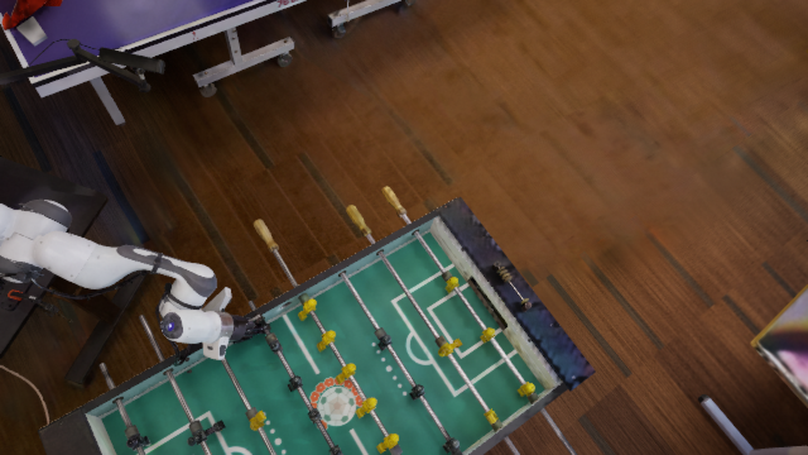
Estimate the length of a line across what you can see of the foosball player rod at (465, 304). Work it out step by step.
Actual size ≈ 67.0 cm
Opposite edges: (414, 232), (534, 400)
Size in pixels = √((534 − 414)² + (400 − 232)²) = 206 px
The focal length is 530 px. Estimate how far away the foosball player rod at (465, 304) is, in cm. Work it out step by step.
Depth = focal length × actual size / size in pixels = 530 × 67.0 / 206 = 172.4 cm
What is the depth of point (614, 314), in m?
2.73
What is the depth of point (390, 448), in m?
1.55
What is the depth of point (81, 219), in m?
1.79
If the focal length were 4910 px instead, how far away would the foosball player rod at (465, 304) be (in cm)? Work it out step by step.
Depth = focal length × actual size / size in pixels = 4910 × 67.0 / 206 = 1596.9 cm
